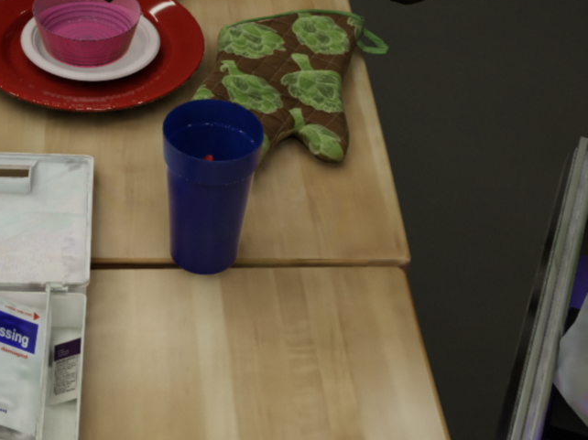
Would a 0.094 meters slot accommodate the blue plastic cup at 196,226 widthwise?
yes

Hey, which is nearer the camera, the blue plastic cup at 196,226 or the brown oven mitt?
the blue plastic cup

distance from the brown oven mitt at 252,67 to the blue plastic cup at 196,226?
~0.3 meters

